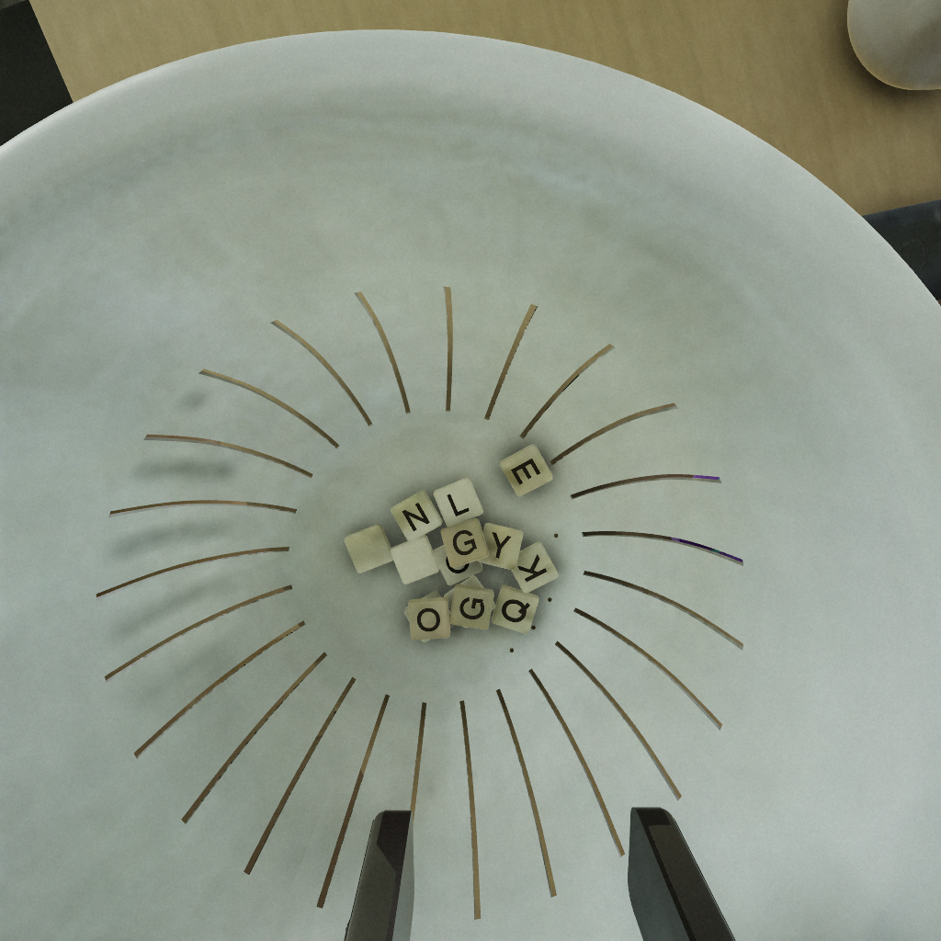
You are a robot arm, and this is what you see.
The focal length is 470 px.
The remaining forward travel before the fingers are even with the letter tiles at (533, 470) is 12.7 cm.
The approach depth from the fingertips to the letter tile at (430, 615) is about 12.4 cm.
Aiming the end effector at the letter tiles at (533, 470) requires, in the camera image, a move up.
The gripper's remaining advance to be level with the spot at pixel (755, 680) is 5.1 cm.
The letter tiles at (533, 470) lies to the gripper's right.
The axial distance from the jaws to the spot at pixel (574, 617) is 12.9 cm.
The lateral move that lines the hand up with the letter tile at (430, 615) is 3.0 cm left.
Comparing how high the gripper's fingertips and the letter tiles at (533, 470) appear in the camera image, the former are lower.
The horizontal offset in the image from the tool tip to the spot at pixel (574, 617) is 3.9 cm right.
